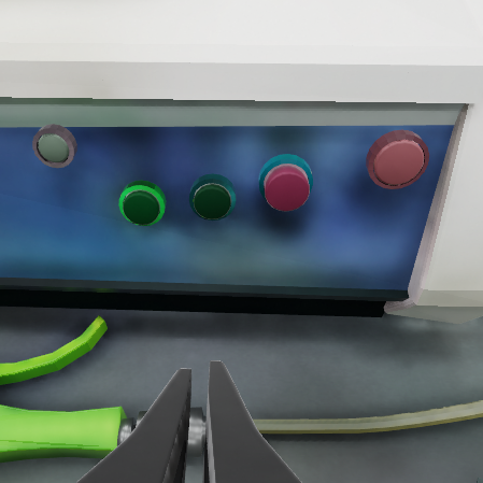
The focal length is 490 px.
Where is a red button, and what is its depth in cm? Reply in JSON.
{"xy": [292, 178], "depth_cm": 18.0}
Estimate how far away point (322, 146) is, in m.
0.192
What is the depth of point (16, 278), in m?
0.241
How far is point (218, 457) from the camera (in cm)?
6.9
